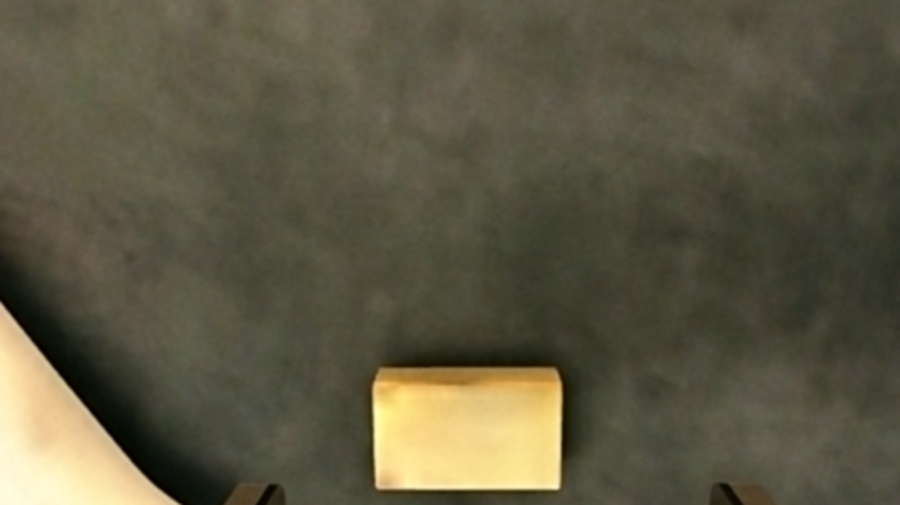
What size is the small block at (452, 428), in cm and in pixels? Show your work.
Physical span ≈ 4.1 cm
Edges: (374, 428), (560, 428)
Apparent span = 560 - 374 = 186 px
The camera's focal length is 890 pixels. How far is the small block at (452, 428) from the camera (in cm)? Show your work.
Depth = focal length * physical span / apparent span = 890 * 4.1 / 186 = 19.6 cm
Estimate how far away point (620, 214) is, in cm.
19.8
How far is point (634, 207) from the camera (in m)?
0.197
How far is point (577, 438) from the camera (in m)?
0.210
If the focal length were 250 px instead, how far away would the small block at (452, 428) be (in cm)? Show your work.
Depth = focal length * physical span / apparent span = 250 * 4.1 / 186 = 5.5 cm
